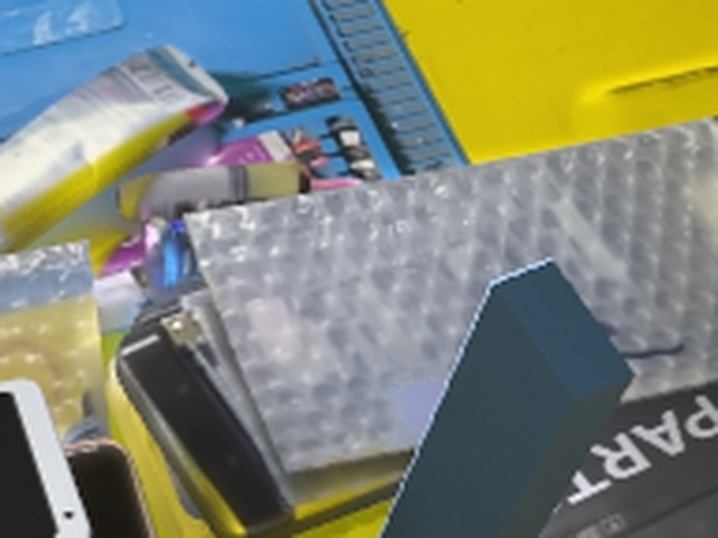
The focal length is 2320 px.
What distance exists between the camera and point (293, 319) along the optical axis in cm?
69.5

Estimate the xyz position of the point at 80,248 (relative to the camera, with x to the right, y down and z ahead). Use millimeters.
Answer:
(-91, -7, 757)

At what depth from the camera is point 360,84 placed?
2.718 feet

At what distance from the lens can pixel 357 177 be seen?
31.67 inches

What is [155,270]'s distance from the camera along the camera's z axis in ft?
2.513

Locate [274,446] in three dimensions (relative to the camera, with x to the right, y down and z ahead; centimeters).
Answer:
(-2.4, 5.1, 66.8)

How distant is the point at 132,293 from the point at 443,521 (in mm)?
166

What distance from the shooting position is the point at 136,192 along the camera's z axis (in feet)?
2.516

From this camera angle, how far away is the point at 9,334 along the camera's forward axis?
73.3 cm

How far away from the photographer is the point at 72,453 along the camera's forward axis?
2.245 feet

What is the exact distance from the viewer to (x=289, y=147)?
808 millimetres

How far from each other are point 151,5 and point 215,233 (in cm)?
15.7

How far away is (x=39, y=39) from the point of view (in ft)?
2.688

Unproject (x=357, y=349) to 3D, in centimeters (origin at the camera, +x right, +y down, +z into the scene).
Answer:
(-0.1, 2.4, 69.3)
